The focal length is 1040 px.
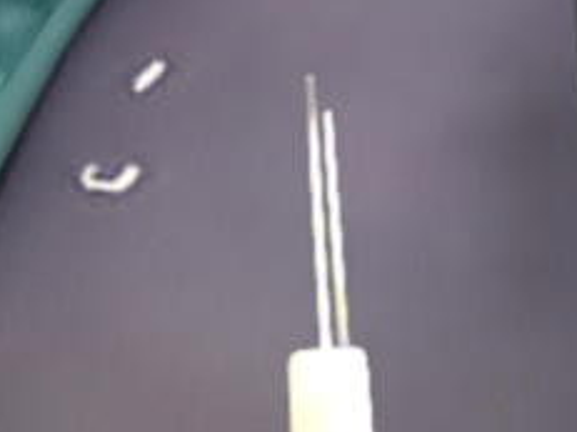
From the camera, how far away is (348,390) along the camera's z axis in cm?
11.4

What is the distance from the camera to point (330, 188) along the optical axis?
0.140 m

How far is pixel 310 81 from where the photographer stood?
14.0cm

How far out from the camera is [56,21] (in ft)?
0.999
